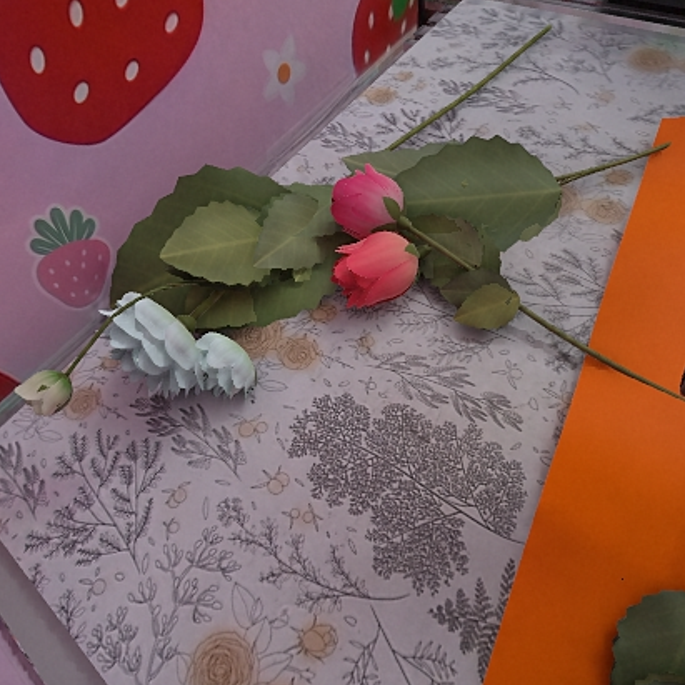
Between the spot at [55, 277] and the white fake flower near [265, 264], the one that lies farther from the camera is the spot at [55, 277].
Looking through the camera, the spot at [272, 34] is about 48 centimetres away.
Behind the spot at [382, 322], at a greater camera distance, sits the spot at [624, 50], by 12 centimetres.
